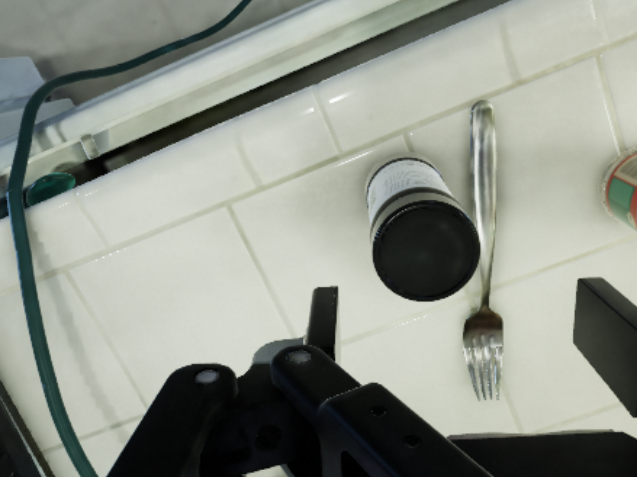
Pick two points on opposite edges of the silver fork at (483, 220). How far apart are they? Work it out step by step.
Real size ≈ 18.1 cm
Edge pixels: (483, 100), (483, 398)
Apparent size = 398 - 100 = 298 px
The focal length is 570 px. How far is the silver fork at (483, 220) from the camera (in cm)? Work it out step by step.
Depth = focal length × real size / apparent size = 570 × 18.1 / 298 = 34.6 cm
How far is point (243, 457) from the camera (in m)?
0.11
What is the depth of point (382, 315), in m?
0.35
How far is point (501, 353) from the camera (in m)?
0.36
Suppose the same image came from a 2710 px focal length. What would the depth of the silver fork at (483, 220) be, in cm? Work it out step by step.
Depth = focal length × real size / apparent size = 2710 × 18.1 / 298 = 164.6 cm
